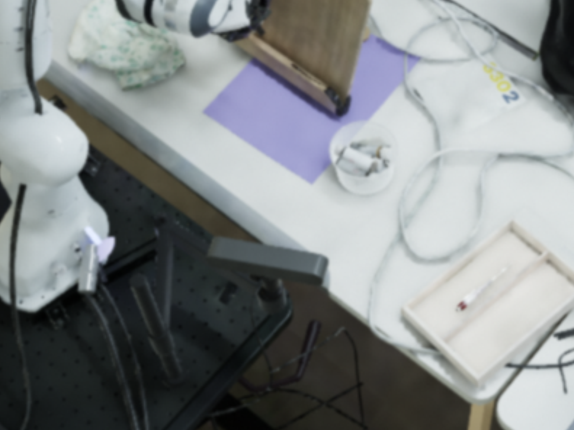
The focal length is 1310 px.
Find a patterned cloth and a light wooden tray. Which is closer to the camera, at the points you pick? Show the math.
Patterned cloth: at (131, 57), depth ≈ 244.5 cm
Light wooden tray: at (525, 298), depth ≈ 214.3 cm
Depths: 214.3 < 244.5
Closer to the camera: light wooden tray
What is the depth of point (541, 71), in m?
2.402
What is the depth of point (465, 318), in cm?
210.8
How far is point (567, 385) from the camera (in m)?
2.073
